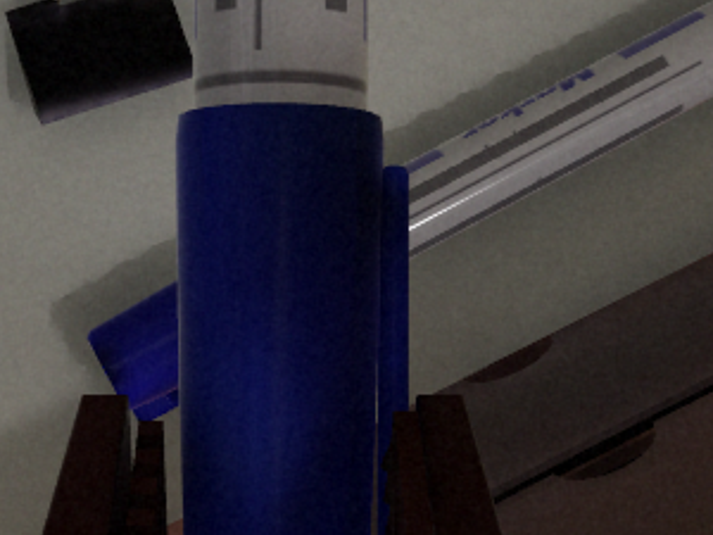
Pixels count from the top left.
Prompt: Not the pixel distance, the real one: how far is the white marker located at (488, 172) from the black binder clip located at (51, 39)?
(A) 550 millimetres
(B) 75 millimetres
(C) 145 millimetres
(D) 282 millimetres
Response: B

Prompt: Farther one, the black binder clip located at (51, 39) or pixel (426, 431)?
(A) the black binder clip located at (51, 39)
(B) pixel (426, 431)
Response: A

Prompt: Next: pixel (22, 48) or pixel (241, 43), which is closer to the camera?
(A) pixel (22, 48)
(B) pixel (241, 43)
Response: B

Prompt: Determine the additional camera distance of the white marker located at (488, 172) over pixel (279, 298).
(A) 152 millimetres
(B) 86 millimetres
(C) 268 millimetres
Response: A

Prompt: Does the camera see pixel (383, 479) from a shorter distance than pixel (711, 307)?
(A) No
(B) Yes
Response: B

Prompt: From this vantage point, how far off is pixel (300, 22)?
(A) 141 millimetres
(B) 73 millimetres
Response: A

